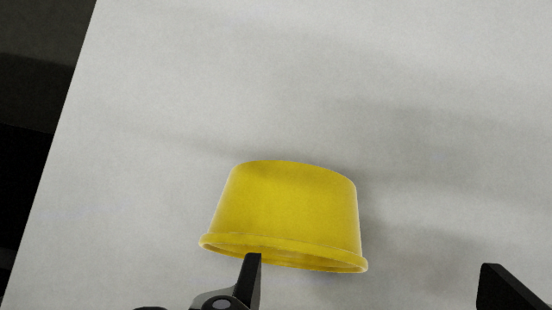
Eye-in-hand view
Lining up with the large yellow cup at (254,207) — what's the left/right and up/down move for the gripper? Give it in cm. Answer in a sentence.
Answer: For a straight-on approach to the large yellow cup, shift the end effector 4.8 cm left and 2.2 cm up.
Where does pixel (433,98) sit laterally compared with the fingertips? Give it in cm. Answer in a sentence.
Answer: For the fingers to line up with pixel (433,98), the hand should shift 6.1 cm right.
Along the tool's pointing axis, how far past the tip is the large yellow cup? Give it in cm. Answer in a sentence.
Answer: To be level with the large yellow cup, the gripper must still advance 0.8 cm.
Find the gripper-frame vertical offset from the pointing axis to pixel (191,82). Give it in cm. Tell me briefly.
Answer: Move 7.9 cm up.
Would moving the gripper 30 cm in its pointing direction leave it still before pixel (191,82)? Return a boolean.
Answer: False
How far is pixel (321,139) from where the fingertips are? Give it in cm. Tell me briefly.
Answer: The separation between the fingertips and pixel (321,139) measures 10.3 cm.
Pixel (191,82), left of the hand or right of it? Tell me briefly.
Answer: Relative to my fingers, pixel (191,82) is on my left.
